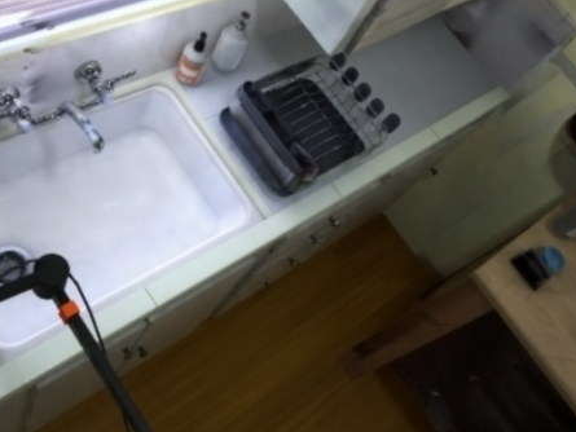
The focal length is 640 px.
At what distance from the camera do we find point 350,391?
2.564m

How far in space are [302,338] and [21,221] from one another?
1.322 metres

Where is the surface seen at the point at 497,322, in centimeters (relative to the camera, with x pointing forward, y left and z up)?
(189.9, -60.7, -30.8)

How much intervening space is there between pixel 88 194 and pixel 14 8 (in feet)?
1.980

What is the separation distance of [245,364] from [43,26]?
154.0 cm

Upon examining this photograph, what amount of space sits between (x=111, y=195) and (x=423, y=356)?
1.184 meters

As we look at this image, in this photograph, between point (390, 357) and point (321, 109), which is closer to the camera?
point (321, 109)

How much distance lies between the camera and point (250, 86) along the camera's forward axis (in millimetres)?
1660

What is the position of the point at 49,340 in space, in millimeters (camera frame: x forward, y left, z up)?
(1319, 495, -259)

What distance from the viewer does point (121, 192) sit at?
68.11 inches

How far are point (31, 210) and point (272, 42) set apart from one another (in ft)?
2.895

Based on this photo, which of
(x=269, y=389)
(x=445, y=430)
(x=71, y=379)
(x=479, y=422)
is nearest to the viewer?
(x=71, y=379)

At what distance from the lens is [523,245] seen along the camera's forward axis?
1.961m

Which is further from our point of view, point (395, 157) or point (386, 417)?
point (386, 417)

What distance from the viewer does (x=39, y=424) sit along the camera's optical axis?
1905mm

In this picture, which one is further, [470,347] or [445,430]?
[445,430]

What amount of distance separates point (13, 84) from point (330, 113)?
891 mm

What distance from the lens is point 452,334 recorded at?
6.764 ft

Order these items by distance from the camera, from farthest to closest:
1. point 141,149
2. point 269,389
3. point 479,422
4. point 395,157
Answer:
point 269,389
point 479,422
point 395,157
point 141,149

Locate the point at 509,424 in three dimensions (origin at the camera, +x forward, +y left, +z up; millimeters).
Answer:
(2037, -681, -643)

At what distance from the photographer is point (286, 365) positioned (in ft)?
8.226

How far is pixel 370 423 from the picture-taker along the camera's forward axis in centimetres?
253.8

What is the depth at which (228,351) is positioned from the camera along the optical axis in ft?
8.005
